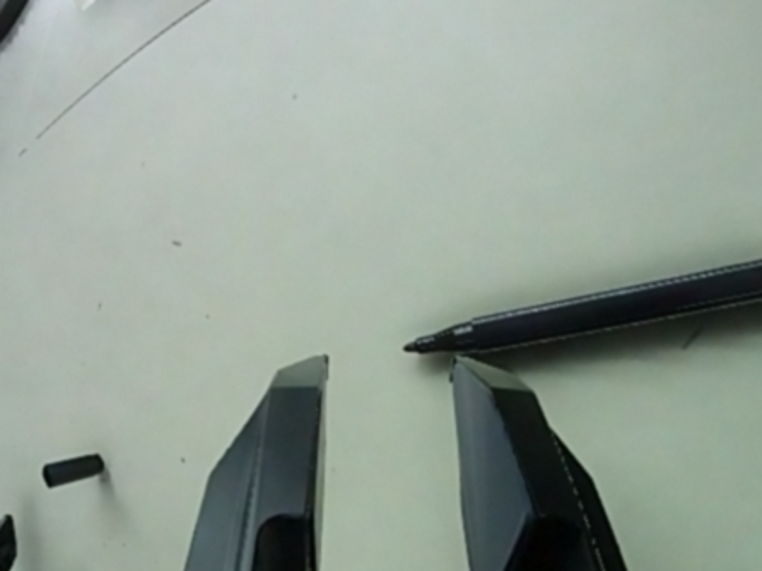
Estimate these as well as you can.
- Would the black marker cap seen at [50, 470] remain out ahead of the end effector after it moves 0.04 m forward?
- yes
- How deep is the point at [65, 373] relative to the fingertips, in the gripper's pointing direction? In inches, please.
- about 4.8 in
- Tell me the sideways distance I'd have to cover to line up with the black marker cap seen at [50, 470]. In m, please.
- left by 0.148 m
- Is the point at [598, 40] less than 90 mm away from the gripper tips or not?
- no
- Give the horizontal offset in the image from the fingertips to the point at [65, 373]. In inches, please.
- left by 6.5 in
